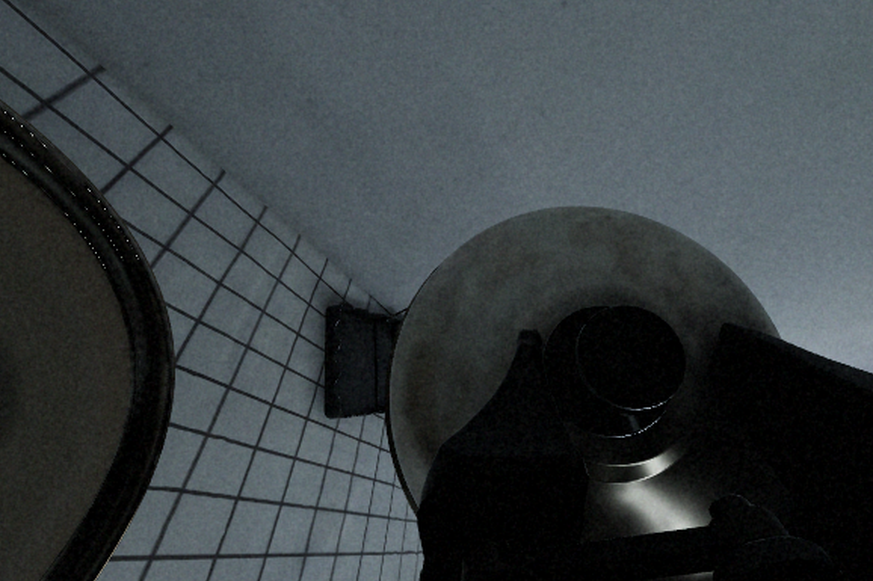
> Is the separation between the spot at [154, 260] and the tool tip below 51 cm? (Y/N)
Y.
> camera image wise should i go up or down to be aiming at the spot at [302, 406]
Down.
> how far left-right is the spot at [8, 169] relative to the hand
Use cm.
Left: 21.7 cm.
> How much lateral travel brings the tool tip in line with the spot at [302, 406], in cm?
Left: 24.6 cm.
> Quick check: fingertips to the spot at [8, 169], along the approach axis, how far, in cm?
2.9 cm.
> How far must the end effector move forward until its tips are level with the spot at [302, 406], in cm?
18.4 cm.
